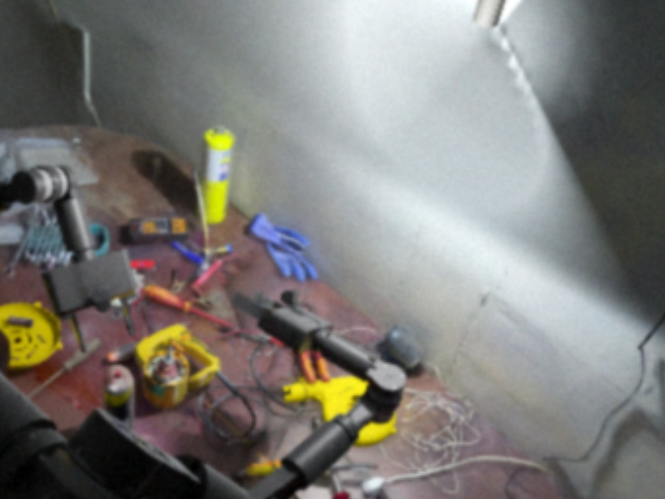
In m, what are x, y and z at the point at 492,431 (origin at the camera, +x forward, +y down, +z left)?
(1.742, 0.372, -0.326)

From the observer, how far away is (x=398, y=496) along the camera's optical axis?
1600 millimetres

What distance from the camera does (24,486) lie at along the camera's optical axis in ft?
2.856

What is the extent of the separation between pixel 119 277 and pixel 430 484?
698mm

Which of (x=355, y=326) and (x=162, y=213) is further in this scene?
(x=162, y=213)

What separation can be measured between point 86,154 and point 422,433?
1100 millimetres

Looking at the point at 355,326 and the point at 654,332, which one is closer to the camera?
the point at 654,332

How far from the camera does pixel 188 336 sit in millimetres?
1701

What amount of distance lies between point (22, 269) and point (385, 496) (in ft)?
2.991

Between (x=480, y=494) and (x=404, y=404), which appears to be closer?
(x=480, y=494)

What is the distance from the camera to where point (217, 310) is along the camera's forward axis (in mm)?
1854

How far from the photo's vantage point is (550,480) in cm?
168.0

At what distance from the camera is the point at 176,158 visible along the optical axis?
2.203m

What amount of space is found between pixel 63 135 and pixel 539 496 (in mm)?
1444

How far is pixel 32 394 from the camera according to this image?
1.619 metres

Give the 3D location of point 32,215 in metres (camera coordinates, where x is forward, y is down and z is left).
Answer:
(1.971, -0.079, 0.693)

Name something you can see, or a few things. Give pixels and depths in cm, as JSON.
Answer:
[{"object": "blue glove", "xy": [287, 260], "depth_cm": 198.2}]

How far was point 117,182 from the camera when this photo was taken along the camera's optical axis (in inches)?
82.72
